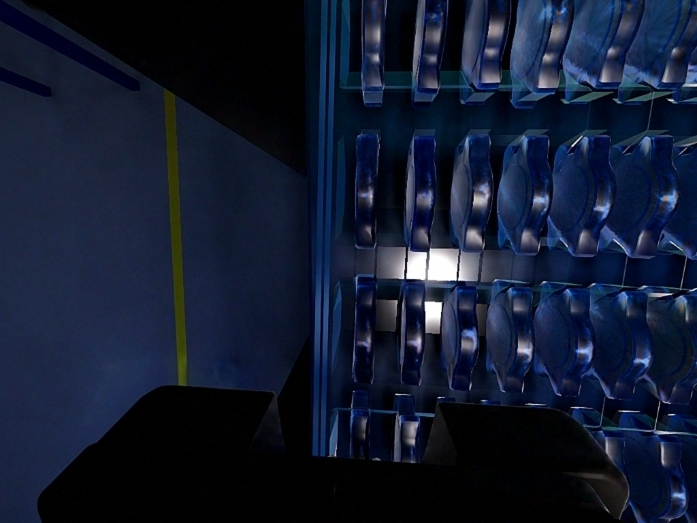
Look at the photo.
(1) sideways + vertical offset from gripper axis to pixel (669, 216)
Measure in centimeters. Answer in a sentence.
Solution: Move the gripper 11.0cm to the right and 10.9cm up.
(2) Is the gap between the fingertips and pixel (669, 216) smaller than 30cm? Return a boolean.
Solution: true
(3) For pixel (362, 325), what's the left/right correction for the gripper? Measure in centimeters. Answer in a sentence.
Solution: It comes to 0.3cm to the right.
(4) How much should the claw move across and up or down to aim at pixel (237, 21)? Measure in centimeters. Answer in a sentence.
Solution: You'd go 8.2cm to the left and 21.5cm up.
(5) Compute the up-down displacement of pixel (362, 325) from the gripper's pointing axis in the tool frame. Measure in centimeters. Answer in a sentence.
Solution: It's 6.5cm up.
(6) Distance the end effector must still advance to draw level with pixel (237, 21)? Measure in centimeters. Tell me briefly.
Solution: Around 12.9cm forward.
